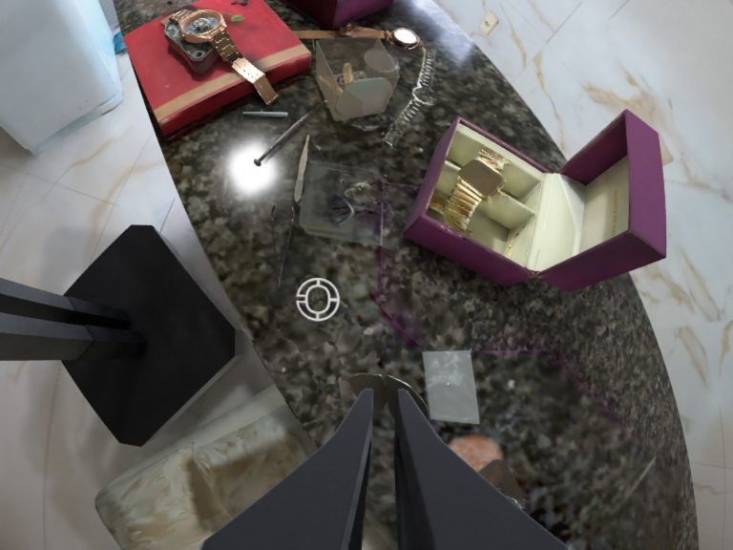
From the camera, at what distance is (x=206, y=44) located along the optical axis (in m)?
0.25

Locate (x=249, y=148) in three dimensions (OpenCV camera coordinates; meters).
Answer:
(-0.103, -0.112, 0.284)

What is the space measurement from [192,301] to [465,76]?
1.03 m

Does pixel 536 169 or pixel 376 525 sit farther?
pixel 536 169

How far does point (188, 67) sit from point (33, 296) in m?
0.62

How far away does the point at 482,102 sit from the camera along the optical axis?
35.2 cm

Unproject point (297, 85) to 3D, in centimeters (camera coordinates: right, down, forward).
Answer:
(-6.8, -18.7, 30.7)

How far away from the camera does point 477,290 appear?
0.30 meters

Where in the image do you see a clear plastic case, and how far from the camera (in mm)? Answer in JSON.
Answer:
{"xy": [367, 99], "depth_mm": 290}

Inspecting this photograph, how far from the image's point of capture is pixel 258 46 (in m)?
0.28

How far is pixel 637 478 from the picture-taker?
30.5 cm

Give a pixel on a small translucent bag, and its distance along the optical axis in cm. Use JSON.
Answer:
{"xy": [459, 378], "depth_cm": 27.9}

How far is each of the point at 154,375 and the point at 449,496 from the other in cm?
120.2

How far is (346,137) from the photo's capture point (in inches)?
12.03

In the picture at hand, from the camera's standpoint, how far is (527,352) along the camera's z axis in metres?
0.30

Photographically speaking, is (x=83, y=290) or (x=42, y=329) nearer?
(x=42, y=329)

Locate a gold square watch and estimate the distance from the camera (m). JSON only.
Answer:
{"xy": [484, 185], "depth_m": 0.255}

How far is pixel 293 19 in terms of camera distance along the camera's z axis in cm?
32.6

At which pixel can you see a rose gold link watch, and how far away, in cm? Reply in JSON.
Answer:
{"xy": [212, 24], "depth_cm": 25.0}

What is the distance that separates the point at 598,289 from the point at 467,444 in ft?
0.75

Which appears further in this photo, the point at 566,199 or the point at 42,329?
the point at 42,329
